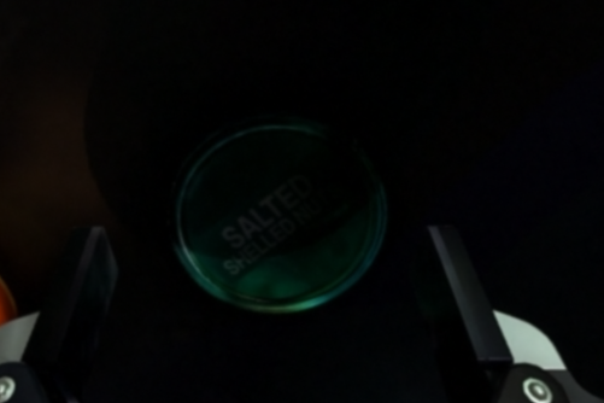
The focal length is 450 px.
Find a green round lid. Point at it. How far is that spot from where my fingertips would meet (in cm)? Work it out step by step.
Where the fingertips would meet: pixel (263, 213), depth ~ 13.6 cm
Green round lid: pixel (270, 216), depth ~ 17.9 cm
Ahead = object depth - fingertip depth = 17.9 - 13.6 = 4.3 cm
Right of the fingertips ~ 0.4 cm
Down from the fingertips ~ 0.6 cm
Distance = sqrt(ahead**2 + right**2 + down**2) = sqrt(4.3**2 + 0.4**2 + 0.6**2) = 4.4 cm
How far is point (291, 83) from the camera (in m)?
0.166
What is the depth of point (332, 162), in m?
0.171
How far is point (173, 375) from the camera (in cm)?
21.5
